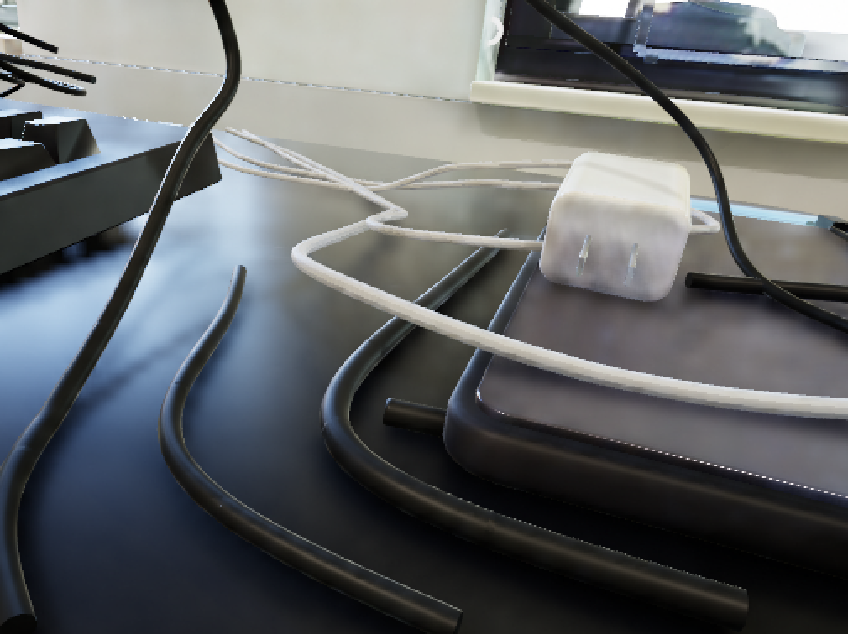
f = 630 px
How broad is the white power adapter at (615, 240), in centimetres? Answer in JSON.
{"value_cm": 3.6}

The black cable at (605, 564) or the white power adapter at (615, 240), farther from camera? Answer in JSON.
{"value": "white power adapter"}

